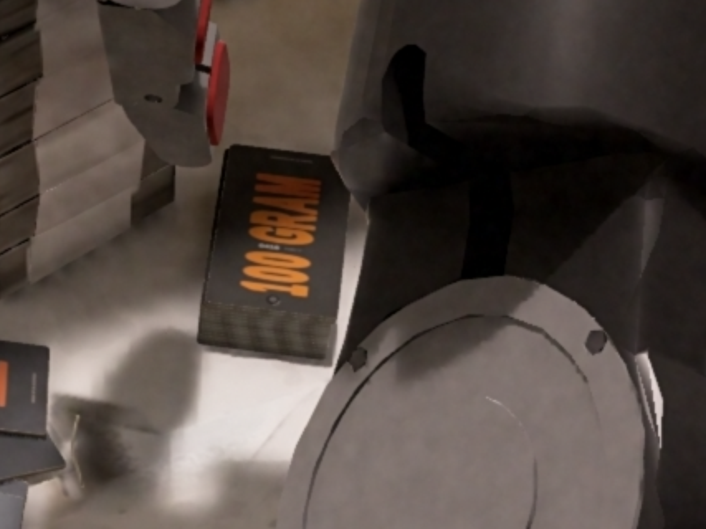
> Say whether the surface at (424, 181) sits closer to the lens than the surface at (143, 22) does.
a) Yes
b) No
a
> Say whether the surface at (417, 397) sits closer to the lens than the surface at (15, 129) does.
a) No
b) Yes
b
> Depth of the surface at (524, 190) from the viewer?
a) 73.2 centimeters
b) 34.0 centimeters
b
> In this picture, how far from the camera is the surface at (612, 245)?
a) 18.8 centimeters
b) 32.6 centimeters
b
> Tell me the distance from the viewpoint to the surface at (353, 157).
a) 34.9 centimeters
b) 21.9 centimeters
a
